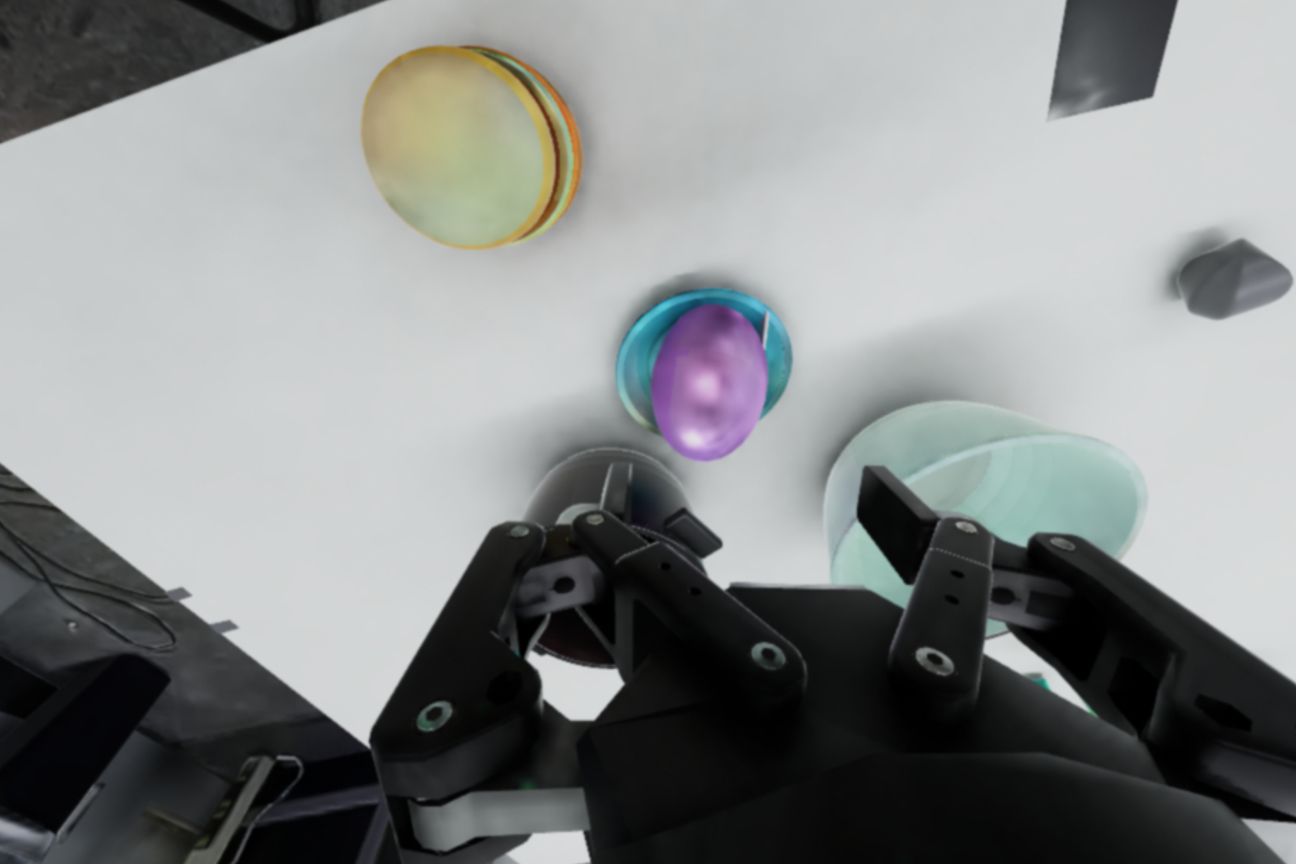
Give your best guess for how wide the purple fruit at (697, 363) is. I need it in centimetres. 6 cm
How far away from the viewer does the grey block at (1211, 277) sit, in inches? 9 in
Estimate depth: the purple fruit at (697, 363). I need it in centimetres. 20 cm
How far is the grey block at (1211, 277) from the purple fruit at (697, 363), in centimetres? 27 cm
